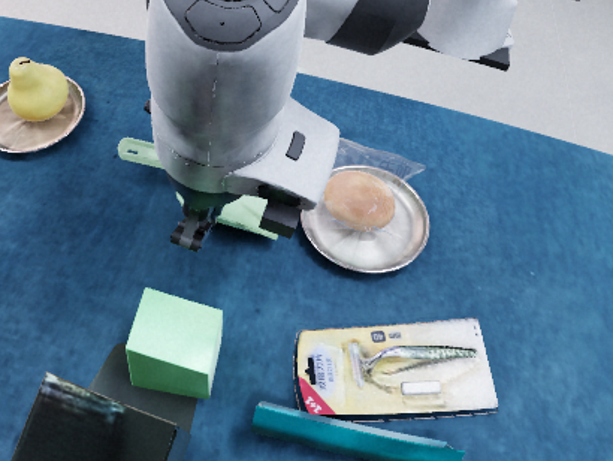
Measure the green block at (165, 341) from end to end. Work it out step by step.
Physical size ≈ 7.2 cm
Edge pixels: (130, 334), (218, 353)
Apparent size = √((218 − 130)² + (353 − 334)²) = 90 px
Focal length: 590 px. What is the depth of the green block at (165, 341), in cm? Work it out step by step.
Depth = focal length × physical size / apparent size = 590 × 7.2 / 90 = 47.2 cm
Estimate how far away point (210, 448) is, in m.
0.461
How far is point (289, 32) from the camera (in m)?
0.278
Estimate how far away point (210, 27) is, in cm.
26.4
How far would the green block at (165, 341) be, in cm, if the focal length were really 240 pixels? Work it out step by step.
Depth = focal length × physical size / apparent size = 240 × 7.2 / 90 = 19.2 cm
